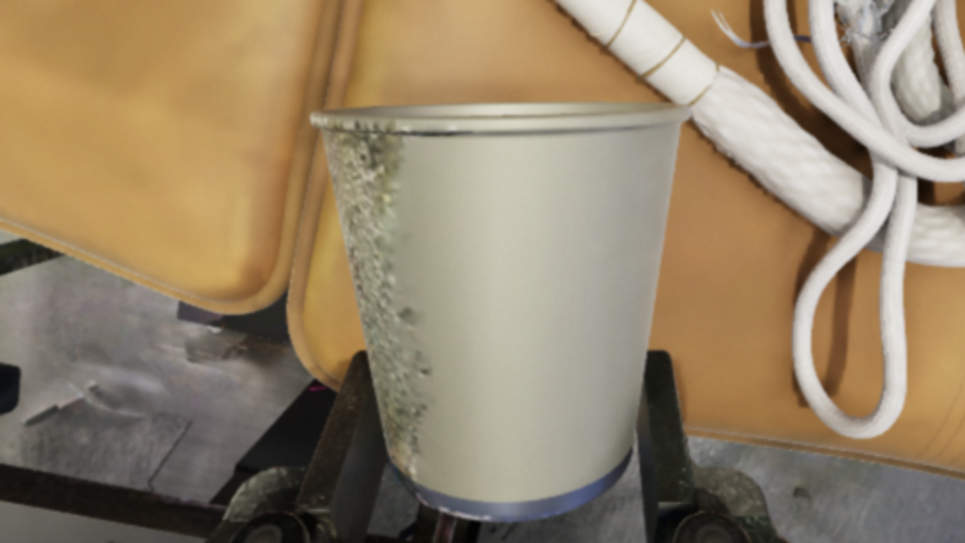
Question: Which way is the thick white rope at <608, 20> from the gripper, left or right?
Answer: Right.

Question: How far do I shift left or right to line up with the tangled white cord at <898, 195>?
Answer: 10.6 cm to the right.

Question: how much further does the gripper need to advance to be level with the tangled white cord at <898, 195>
Answer: 5.3 cm.

Question: gripper axis vs the white cord at <928, 135>: inside 5 cm?
Answer: No.

Question: Along the approach vector, what's the offset from the TCP to the thick white rope at <608, 20>?
Answer: 6.2 cm.

